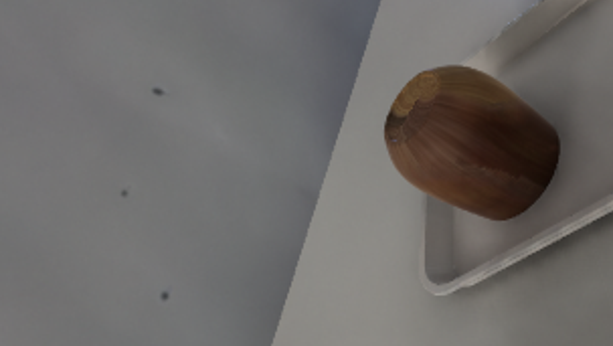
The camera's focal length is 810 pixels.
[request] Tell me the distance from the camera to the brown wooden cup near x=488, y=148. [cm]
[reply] 43.7 centimeters
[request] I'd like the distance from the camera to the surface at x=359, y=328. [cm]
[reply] 56.5 centimeters
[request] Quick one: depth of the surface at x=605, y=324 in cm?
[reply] 38.8 centimeters
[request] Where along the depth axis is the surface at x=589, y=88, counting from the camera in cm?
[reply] 46.7 centimeters
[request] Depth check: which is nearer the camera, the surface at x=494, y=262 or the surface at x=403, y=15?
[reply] The surface at x=494, y=262
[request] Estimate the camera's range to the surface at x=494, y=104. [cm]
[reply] 44.0 centimeters
